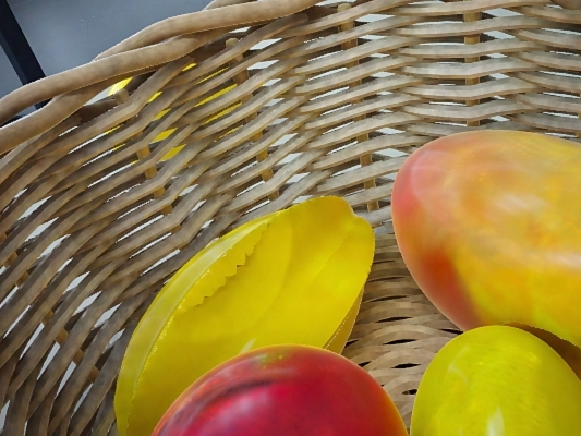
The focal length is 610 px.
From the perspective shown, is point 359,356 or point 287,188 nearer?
point 359,356

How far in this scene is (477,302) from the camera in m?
0.14

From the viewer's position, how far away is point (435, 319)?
0.604ft

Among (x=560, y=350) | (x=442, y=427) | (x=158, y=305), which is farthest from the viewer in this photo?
(x=158, y=305)

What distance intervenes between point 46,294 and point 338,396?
98 mm

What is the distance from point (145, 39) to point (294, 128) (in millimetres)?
56

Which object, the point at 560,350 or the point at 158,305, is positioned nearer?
the point at 560,350

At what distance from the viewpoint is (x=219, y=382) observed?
0.10m

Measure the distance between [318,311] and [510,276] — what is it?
47 mm

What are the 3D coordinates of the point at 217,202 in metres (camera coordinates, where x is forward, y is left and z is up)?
(0.204, 0.024, 0.005)

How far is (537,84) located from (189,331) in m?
0.11

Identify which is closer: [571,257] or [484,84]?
[571,257]

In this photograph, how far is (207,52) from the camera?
0.17 metres

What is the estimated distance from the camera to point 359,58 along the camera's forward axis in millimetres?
178

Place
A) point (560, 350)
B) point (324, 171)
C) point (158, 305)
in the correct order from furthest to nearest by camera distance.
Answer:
point (324, 171), point (158, 305), point (560, 350)

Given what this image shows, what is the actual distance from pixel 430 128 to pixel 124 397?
0.393 ft

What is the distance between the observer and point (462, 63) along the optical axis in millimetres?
173

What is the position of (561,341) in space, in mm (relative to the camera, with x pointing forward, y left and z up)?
(145, -65, -29)

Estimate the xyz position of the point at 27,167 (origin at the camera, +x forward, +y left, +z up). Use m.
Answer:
(0.152, 0.064, 0.012)

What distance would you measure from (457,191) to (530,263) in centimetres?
2.6

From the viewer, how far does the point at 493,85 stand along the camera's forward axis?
0.17 m

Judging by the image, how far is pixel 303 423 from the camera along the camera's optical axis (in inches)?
3.83

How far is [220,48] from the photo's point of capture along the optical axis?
17.4 cm
